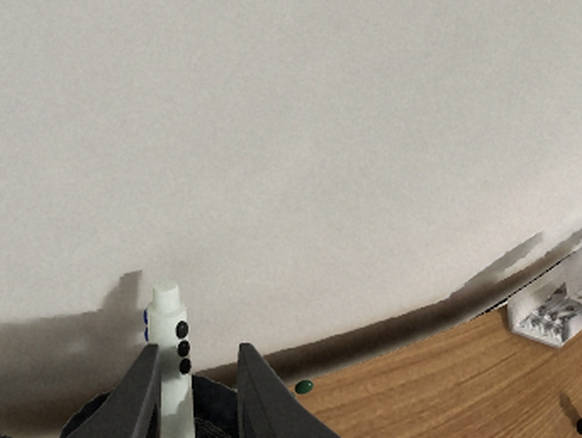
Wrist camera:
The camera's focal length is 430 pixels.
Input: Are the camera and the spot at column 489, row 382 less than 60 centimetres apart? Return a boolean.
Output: True
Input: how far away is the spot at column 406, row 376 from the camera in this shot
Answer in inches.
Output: About 10.2 inches.
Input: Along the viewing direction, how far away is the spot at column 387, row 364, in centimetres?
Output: About 25.8 centimetres.
